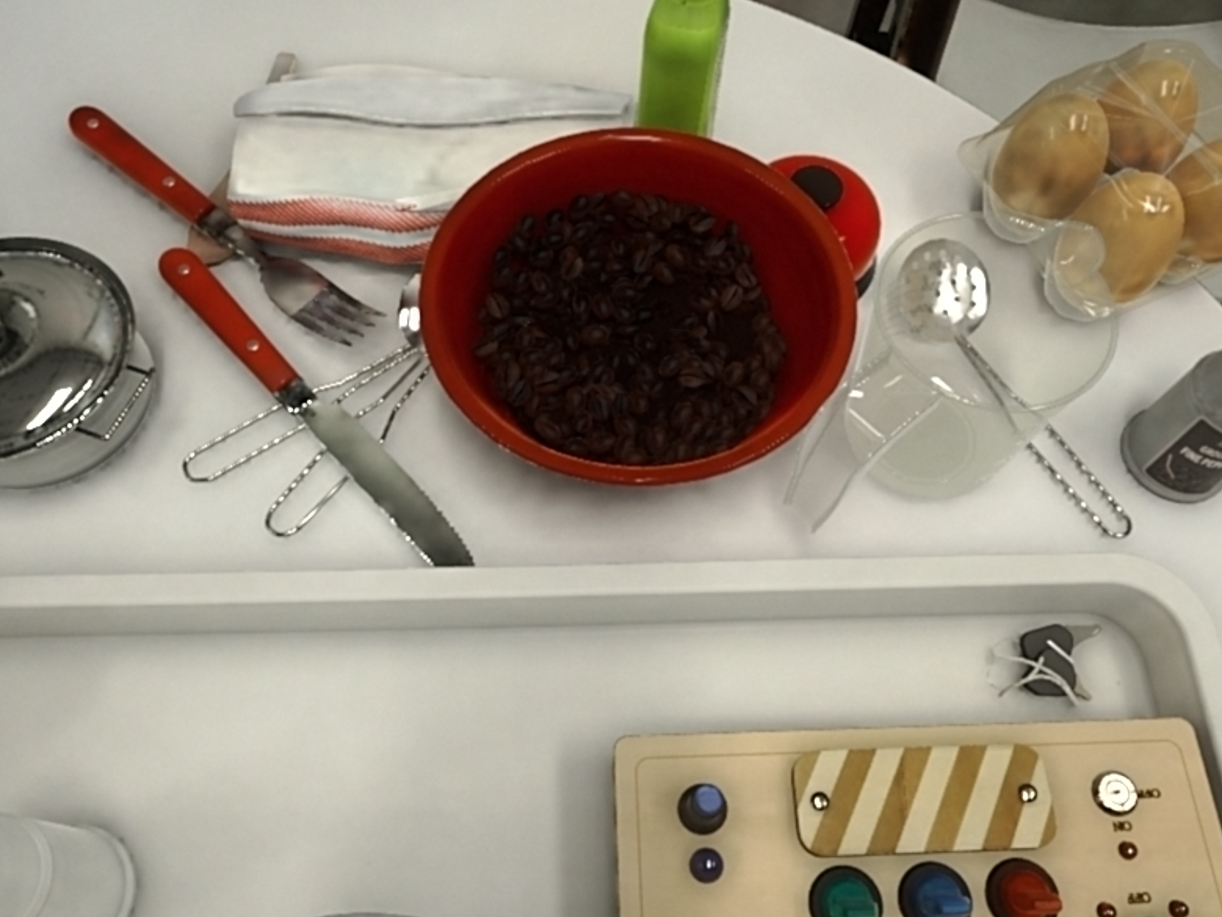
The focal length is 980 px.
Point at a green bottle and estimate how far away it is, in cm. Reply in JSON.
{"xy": [685, 27], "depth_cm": 37.6}
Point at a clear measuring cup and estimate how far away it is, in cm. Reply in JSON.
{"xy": [961, 356], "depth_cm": 40.5}
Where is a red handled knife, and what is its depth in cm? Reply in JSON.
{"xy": [420, 530], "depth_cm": 37.4}
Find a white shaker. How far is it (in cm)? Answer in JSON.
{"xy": [41, 877], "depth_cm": 27.1}
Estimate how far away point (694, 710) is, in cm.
35.1
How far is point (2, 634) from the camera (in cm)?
34.6
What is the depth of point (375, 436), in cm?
39.6
